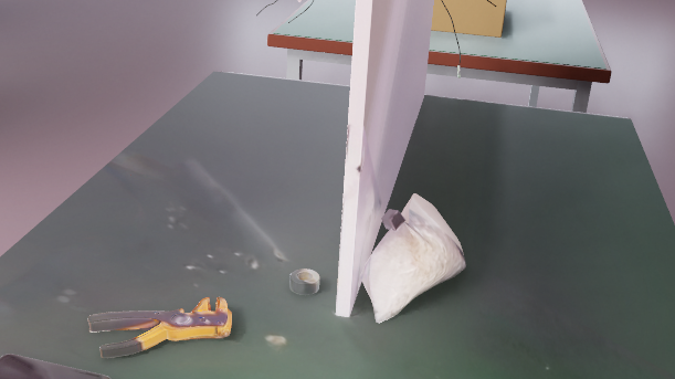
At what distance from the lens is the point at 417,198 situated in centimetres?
126.3

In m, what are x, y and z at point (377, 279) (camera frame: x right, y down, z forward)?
(0.053, 0.120, 1.089)

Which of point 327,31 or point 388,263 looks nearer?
point 388,263

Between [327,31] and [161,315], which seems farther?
[327,31]

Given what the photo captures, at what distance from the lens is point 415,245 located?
108.4 cm

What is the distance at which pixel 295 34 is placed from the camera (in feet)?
7.95

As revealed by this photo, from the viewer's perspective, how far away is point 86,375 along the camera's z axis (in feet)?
3.02

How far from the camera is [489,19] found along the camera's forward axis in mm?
2520

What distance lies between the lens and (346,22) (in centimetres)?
260.2

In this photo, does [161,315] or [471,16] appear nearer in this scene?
[161,315]

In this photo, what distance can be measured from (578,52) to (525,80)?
0.644ft

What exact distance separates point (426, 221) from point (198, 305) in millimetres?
352

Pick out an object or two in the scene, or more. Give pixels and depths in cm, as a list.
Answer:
- yellow wire stripper (181, 324): 100.5 cm
- tape roll (297, 284): 111.5 cm

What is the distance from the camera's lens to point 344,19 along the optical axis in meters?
2.64

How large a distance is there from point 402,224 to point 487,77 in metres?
1.39

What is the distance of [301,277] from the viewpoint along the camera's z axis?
1.14 m

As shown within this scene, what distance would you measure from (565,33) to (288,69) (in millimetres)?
911

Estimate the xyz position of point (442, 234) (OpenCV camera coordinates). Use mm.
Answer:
(150, 65, 1163)
